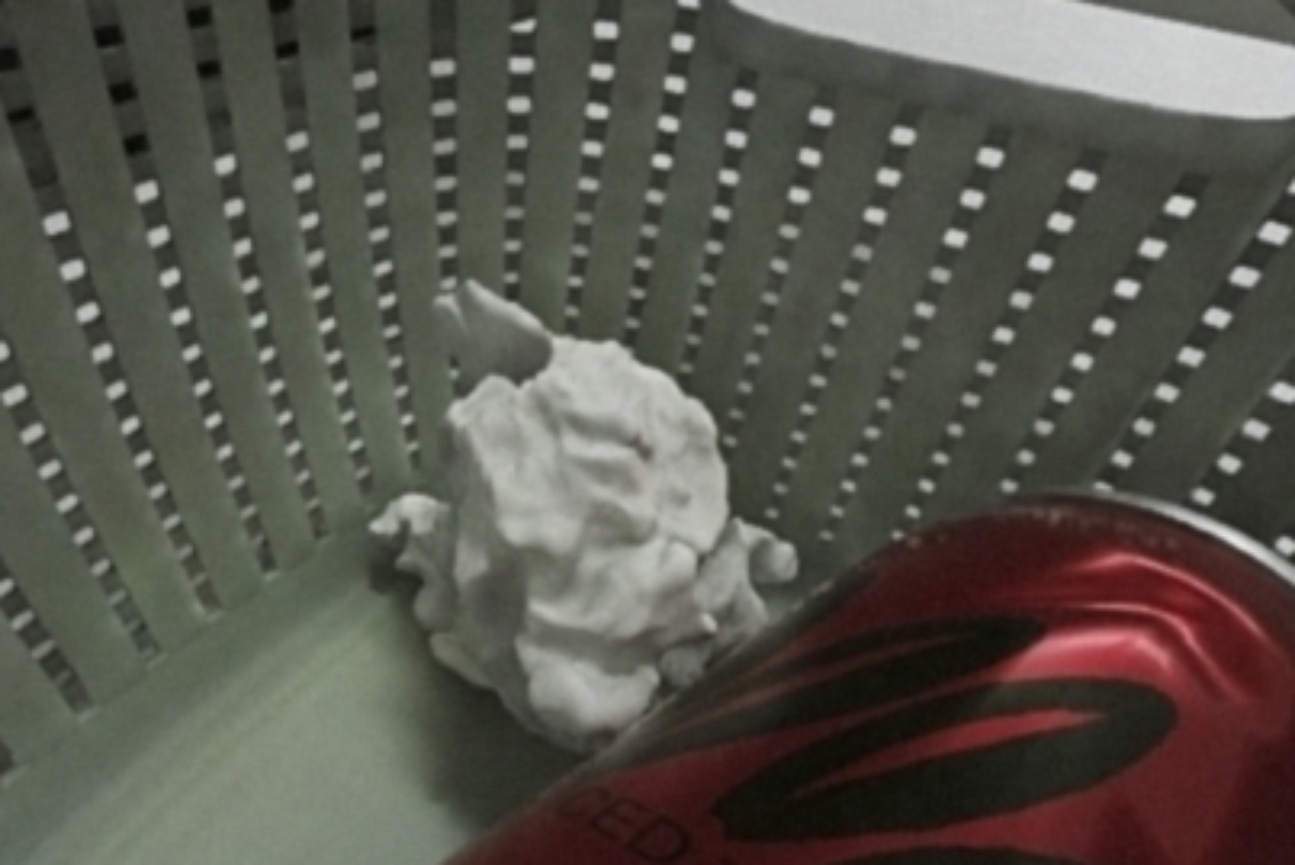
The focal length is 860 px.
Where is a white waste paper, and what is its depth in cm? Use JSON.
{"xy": [563, 477], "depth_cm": 8.6}
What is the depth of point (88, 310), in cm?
20.3
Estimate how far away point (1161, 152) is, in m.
0.098
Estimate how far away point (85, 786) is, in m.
0.114
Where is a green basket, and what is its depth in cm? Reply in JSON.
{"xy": [306, 805], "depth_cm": 11.4}
